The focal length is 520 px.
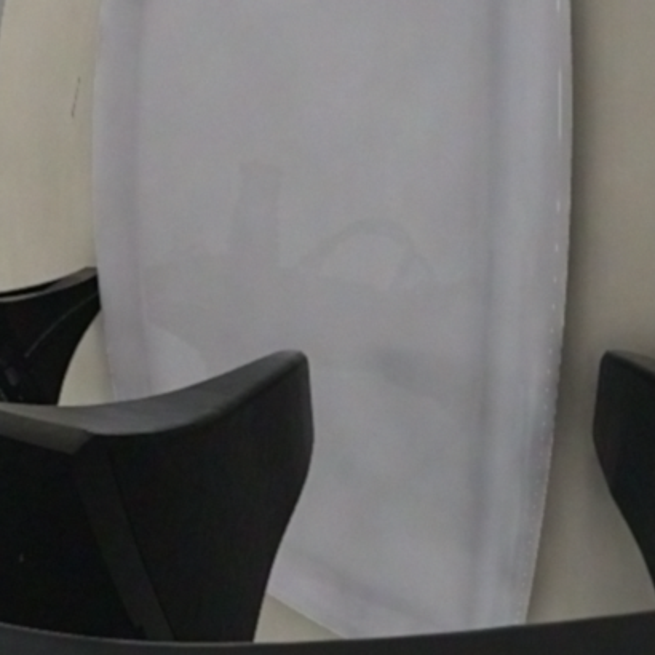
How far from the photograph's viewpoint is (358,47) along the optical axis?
0.112 metres

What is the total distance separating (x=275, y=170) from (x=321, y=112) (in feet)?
0.075

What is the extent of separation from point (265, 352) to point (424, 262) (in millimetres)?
65

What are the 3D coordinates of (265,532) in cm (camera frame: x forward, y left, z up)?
(7.9, 1.1, -3.3)

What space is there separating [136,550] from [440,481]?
0.325 feet

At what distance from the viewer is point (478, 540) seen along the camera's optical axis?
0.125m

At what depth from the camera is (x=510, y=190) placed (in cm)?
9.1

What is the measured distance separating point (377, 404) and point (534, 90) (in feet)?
0.287

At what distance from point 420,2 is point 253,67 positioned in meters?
0.058

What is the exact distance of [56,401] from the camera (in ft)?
0.646

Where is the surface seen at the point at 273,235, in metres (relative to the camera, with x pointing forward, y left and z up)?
(0.146, 0.016, 0.026)

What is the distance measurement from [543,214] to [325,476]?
0.108m

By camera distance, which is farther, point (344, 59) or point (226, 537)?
point (344, 59)

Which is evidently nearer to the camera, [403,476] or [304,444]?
[304,444]

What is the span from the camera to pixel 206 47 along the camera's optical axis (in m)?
0.150

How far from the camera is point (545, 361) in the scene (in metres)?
0.091

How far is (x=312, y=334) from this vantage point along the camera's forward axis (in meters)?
0.145

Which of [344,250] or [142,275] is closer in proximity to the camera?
[344,250]

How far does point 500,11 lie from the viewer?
0.085 m

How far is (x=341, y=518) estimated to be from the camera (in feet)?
0.523

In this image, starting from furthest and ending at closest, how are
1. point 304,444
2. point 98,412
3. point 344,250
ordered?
point 344,250 > point 304,444 > point 98,412

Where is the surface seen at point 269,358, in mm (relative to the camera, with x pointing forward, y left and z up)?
(96, 11, -6)

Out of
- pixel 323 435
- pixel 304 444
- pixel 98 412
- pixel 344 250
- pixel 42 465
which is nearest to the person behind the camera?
pixel 42 465
